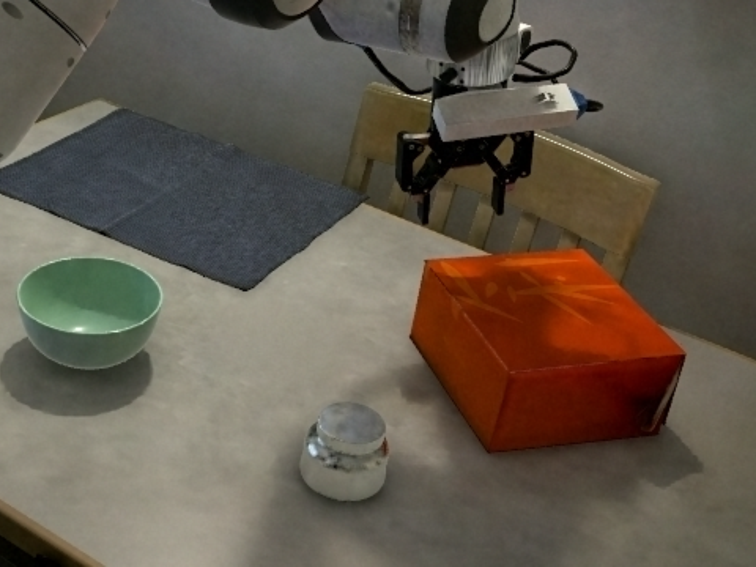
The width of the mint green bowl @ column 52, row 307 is 5.6 inches.
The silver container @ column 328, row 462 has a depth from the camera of 42.9 inches.
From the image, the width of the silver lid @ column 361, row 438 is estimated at 2.4 inches.
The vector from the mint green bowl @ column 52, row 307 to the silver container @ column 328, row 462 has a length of 14.8 inches.
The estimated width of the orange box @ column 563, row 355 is 10.3 inches.
